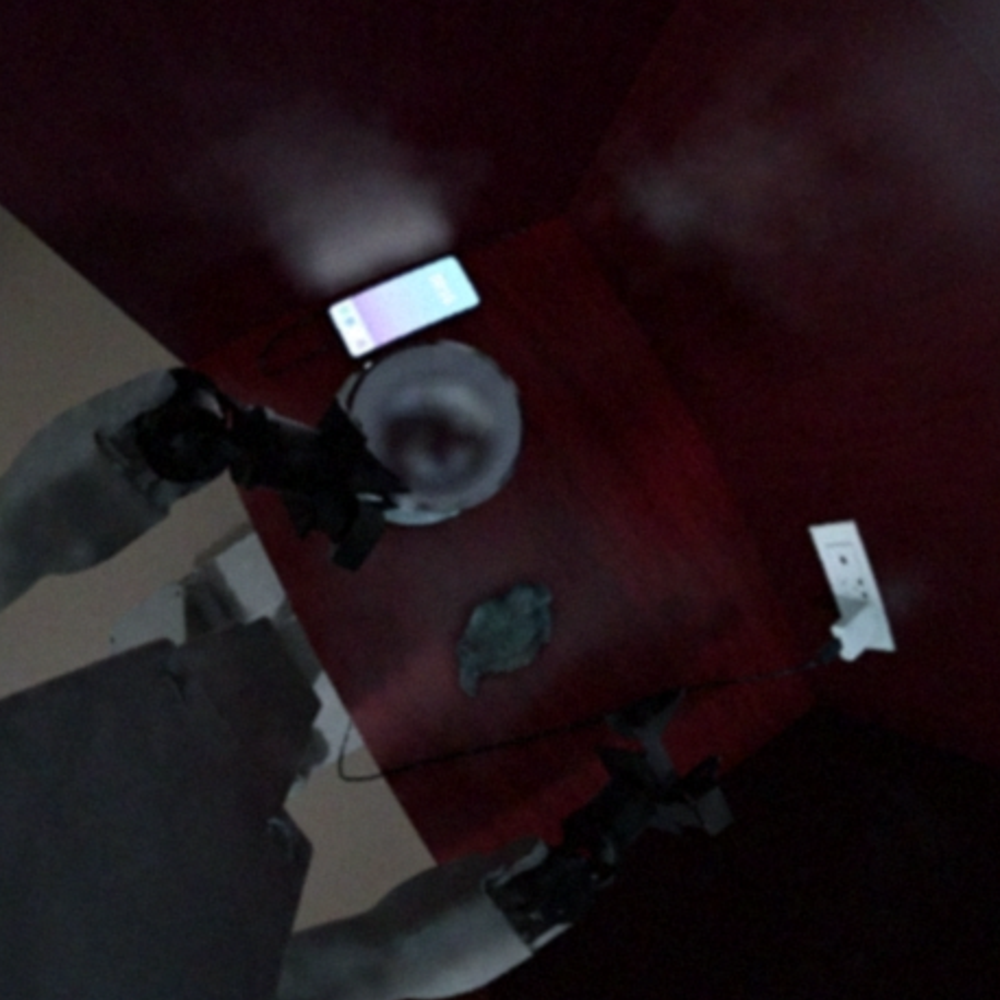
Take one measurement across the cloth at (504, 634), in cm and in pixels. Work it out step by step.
Real size ~ 11.8 cm
Opposite edges: (458, 663), (547, 608)
Size in the image = sqrt((547 - 458)**2 + (663 - 608)**2) = 105 px
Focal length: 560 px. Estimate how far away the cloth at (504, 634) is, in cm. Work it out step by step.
Distance from the camera = focal length * real size / size in the image = 560 * 11.8 / 105 = 62.9 cm
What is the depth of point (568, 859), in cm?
40.2
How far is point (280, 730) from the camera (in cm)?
58.3
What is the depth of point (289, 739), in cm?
59.2
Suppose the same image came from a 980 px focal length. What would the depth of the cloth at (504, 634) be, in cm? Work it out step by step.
Distance from the camera = focal length * real size / size in the image = 980 * 11.8 / 105 = 110.1 cm
